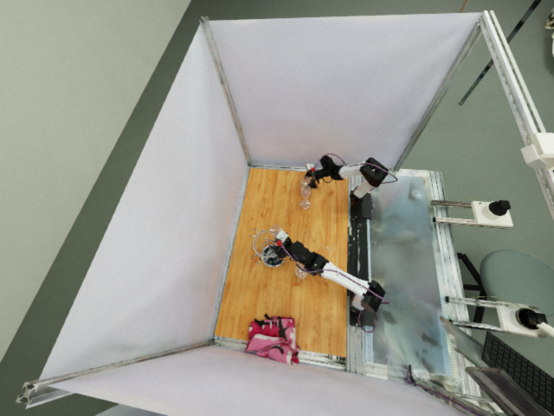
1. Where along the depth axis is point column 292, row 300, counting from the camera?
Roughly 133.0cm.
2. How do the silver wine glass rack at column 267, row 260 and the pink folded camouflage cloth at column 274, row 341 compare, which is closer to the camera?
The pink folded camouflage cloth.
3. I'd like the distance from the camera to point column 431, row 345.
Roughly 117.9cm.
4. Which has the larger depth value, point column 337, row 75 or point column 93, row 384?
Point column 337, row 75.
